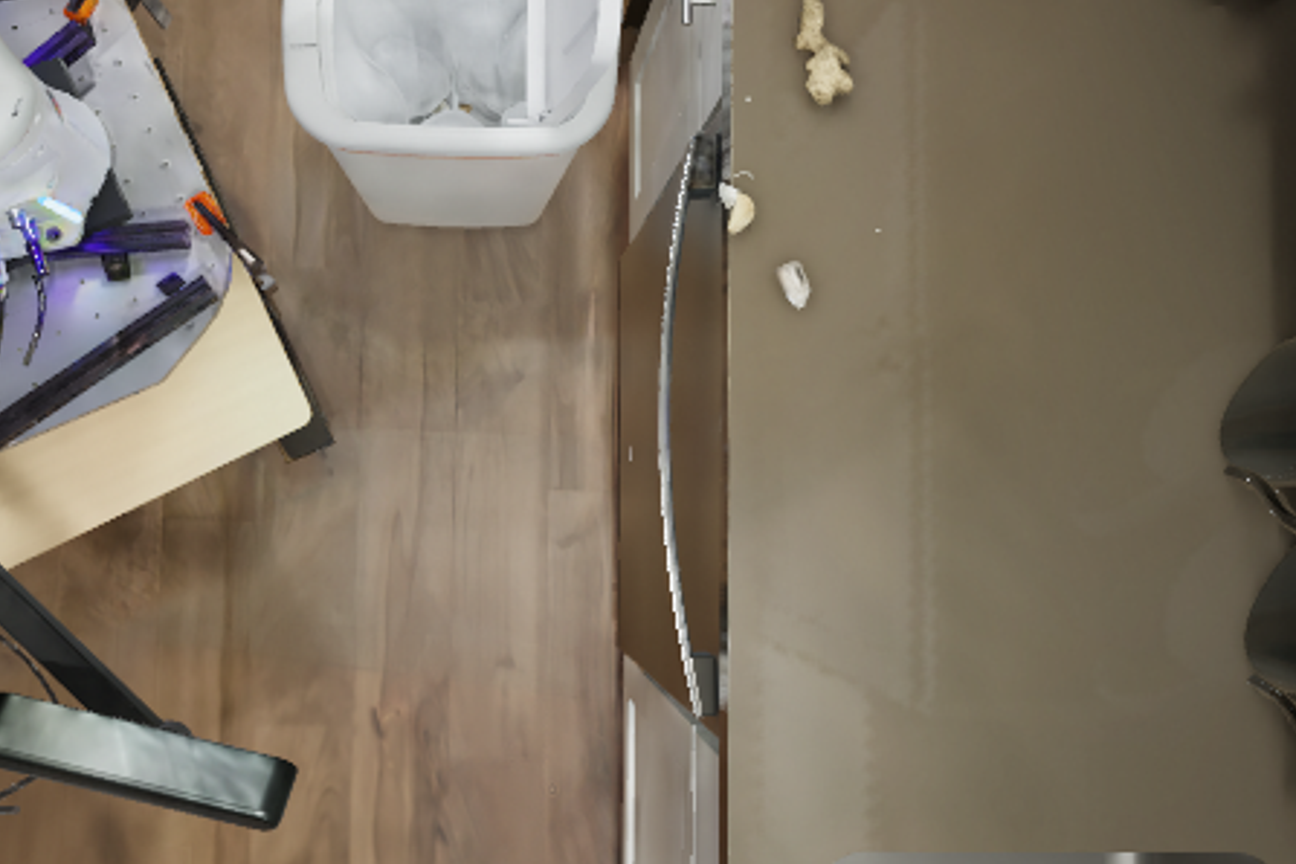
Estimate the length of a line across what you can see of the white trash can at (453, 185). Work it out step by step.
Physical size: about 27.9 cm
Edges: (353, 185), (556, 187)
Size in pixels = sqrt((556 - 353)^2 + (187 - 185)^2) = 203 px
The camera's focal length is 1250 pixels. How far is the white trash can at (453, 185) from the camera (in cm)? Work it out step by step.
Depth = focal length * physical size / size in pixels = 1250 * 27.9 / 203 = 171.8 cm
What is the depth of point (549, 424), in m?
2.001
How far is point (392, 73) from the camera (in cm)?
180.2
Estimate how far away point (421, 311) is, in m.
2.006
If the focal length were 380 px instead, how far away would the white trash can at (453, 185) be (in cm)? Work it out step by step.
Depth = focal length * physical size / size in pixels = 380 * 27.9 / 203 = 52.2 cm
